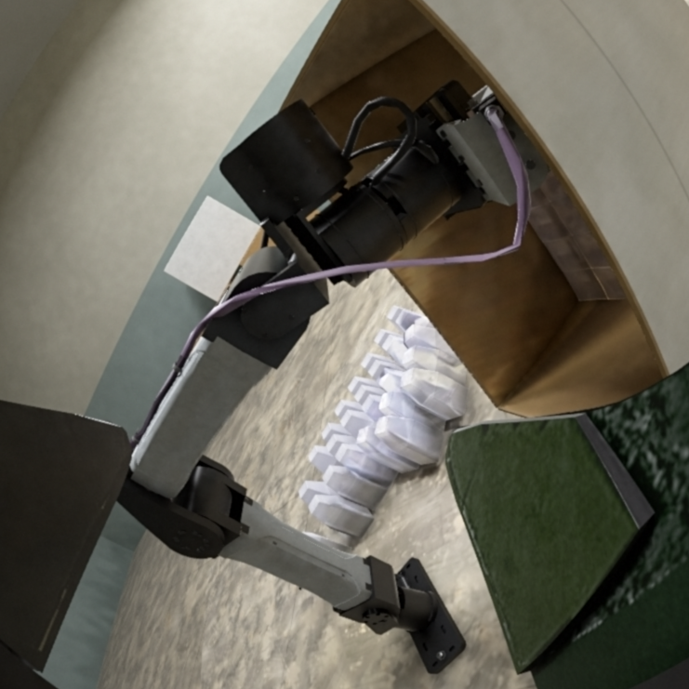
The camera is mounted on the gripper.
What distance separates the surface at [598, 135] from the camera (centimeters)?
18.8
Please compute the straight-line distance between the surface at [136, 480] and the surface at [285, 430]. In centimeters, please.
125.0
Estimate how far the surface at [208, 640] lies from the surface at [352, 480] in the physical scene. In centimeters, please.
88.2
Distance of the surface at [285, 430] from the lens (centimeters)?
158.9
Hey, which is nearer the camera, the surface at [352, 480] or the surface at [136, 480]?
surface at [136, 480]
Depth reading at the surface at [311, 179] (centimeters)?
25.4
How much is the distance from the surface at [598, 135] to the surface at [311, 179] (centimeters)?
17.2
